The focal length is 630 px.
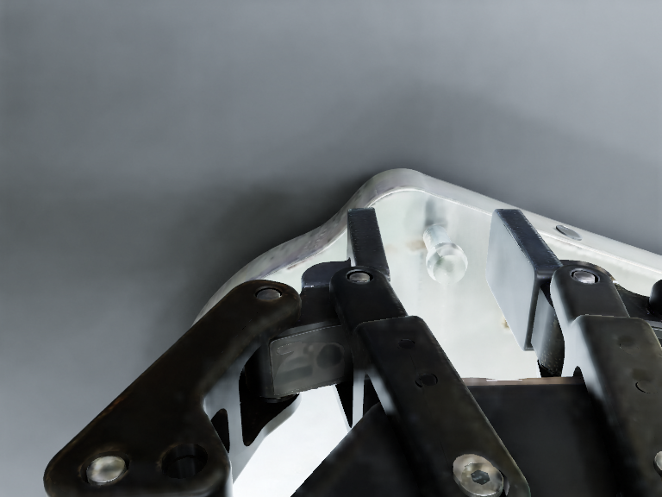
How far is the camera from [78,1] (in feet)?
0.611

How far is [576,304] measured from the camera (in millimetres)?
118

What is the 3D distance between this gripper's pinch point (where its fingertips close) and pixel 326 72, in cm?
6.4

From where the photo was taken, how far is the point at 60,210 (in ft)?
0.704

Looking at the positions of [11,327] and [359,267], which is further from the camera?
[11,327]

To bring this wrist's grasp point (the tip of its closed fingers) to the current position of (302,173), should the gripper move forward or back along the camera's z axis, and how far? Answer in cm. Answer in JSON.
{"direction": "forward", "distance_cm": 3.7}

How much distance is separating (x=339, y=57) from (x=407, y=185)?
0.148 feet

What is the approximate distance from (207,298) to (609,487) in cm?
17.0

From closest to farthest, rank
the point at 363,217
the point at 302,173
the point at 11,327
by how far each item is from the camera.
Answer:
the point at 363,217 < the point at 302,173 < the point at 11,327

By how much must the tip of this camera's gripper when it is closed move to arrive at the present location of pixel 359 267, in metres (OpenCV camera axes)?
(-0.021, 0.007, -0.044)

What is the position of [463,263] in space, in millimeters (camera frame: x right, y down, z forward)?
(37, 4, 178)

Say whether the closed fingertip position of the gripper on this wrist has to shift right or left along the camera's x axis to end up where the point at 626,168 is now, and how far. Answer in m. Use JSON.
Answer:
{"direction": "right", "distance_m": 0.073}

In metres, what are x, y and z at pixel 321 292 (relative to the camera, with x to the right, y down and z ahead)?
(-0.002, 0.009, 0.133)

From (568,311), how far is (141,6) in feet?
0.488

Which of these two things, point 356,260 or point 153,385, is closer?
point 153,385

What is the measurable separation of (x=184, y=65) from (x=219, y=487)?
148 mm

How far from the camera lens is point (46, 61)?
194 mm

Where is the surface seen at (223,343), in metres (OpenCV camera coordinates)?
(-0.018, 0.016, 0.106)

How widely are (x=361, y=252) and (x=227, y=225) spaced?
0.284 feet

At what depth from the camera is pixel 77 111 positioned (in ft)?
0.657

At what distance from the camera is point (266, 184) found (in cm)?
21.2

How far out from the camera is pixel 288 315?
0.117 metres

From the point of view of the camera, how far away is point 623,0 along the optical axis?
190 millimetres

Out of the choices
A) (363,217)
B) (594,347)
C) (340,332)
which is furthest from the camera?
(363,217)

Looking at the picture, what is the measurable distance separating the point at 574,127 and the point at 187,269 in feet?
0.462

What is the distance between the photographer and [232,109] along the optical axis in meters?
0.201
